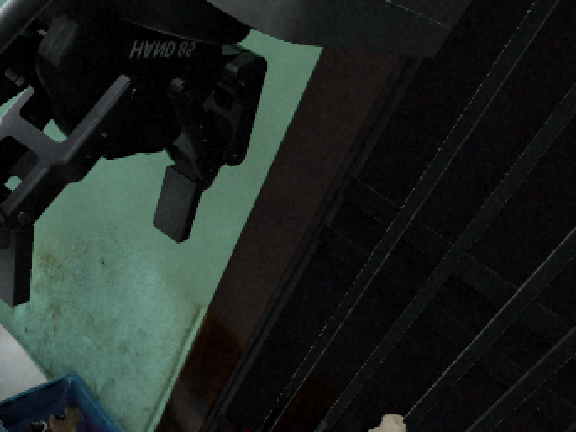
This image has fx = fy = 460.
> How far away does the point at (573, 318) sit from the point where this was shot?
A: 629 mm
B: 1081 mm
C: 367 mm
C
> Along the viewing direction, how far away is the point at (472, 121)?
A: 349 mm
B: 748 mm
C: 238 mm
D: 511 mm
A
> How far does the point at (31, 100) lie from the point of view of this shot?
A: 166 mm
B: 331 mm
C: 83 mm
D: 659 mm
A
> I need to know if the point at (361, 379) is closer than 1000 mm to the camera.
A: No
B: Yes
B
> Now find how far the point at (88, 27) is from the point at (329, 237).
A: 1962 mm
B: 594 mm
C: 327 mm
D: 1080 mm
C
> Who's closer to the camera, the point at (88, 27) or the point at (329, 237)?
A: the point at (88, 27)
B: the point at (329, 237)
A
